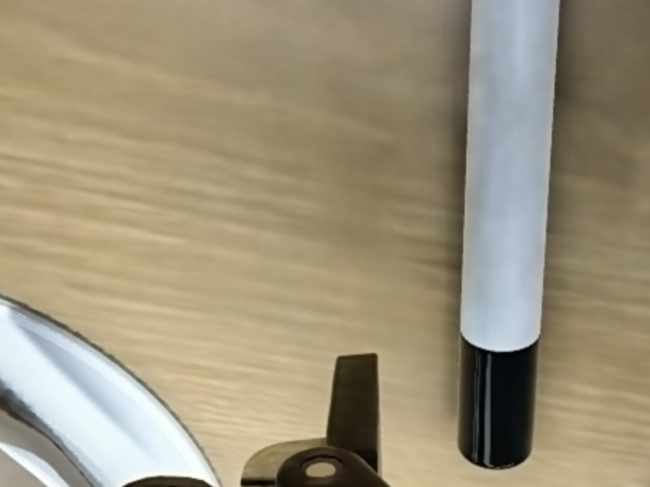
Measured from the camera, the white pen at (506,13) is 17.4 cm away.
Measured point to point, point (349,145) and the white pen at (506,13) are 4.7 cm apart.
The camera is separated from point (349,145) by 20.6 cm.
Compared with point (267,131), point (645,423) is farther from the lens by 3.4 cm.
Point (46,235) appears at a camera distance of 21.9 cm.
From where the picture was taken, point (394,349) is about 23.1 cm away.
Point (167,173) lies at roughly 21.1 cm from the camera.
